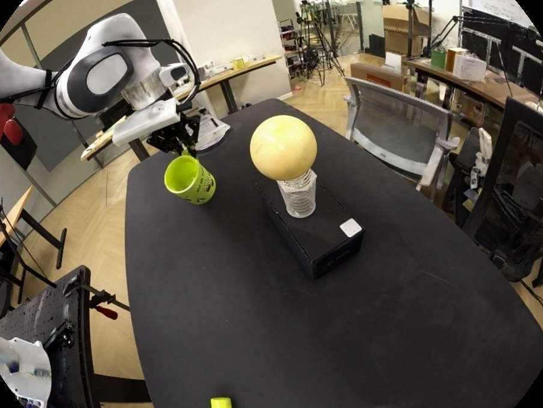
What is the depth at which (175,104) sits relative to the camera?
0.943 feet

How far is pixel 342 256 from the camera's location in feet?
1.110

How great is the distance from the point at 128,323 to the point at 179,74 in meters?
1.459

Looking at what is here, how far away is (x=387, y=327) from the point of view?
27.4 cm

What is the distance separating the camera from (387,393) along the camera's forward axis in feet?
0.673

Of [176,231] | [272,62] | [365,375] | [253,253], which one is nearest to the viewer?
[365,375]

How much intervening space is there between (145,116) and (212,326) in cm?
36.9

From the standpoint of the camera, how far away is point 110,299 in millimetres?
478

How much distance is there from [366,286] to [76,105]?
1.704 ft

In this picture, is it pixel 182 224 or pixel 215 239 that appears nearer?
pixel 215 239

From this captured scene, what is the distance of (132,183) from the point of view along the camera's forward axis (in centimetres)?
68.5

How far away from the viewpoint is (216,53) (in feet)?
5.862

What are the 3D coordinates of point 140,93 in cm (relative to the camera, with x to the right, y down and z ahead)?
(-21.9, -18.4, 29.0)

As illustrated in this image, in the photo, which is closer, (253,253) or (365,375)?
(365,375)

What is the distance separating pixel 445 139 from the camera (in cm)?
61.6

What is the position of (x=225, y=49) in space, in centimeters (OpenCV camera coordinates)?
(-46.4, -155.7, 180.1)

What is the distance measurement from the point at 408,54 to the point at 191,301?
4.973ft

